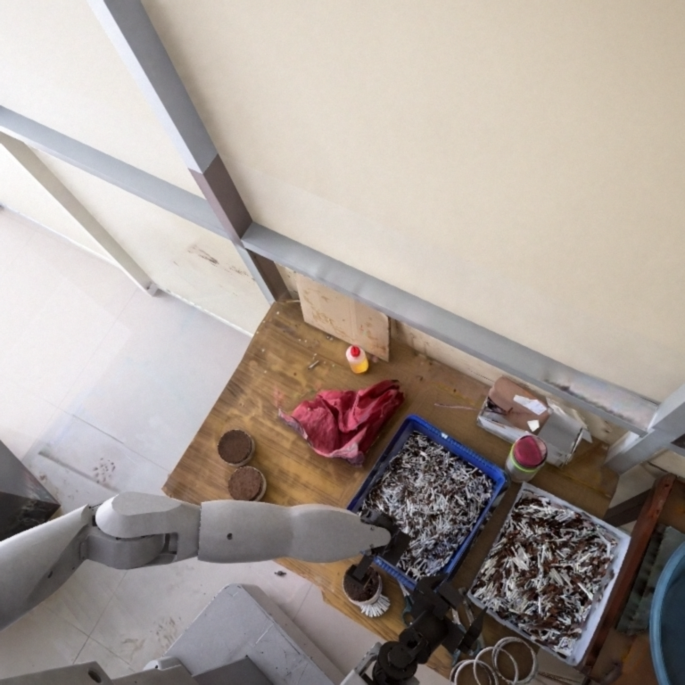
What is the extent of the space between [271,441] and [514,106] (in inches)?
41.79

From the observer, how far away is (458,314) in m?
1.24

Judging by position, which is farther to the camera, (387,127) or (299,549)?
(299,549)

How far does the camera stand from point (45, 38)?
114.2 centimetres

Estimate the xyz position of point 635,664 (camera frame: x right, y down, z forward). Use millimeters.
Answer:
(591, 651, 1299)

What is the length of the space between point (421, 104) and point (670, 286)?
38.4 centimetres

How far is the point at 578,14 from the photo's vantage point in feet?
1.78

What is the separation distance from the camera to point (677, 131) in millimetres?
593

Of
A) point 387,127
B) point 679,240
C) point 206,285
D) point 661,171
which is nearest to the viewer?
point 661,171

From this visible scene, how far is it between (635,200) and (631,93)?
151 mm

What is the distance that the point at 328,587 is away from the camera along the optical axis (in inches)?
55.68

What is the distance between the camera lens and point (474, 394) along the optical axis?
152.1 cm

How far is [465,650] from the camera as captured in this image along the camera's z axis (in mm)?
1140

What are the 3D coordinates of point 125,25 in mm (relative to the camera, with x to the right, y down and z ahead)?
(-293, -428, 870)

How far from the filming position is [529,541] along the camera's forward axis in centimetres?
135.4

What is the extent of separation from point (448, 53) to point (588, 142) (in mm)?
170

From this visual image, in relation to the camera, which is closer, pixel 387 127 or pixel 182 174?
pixel 387 127
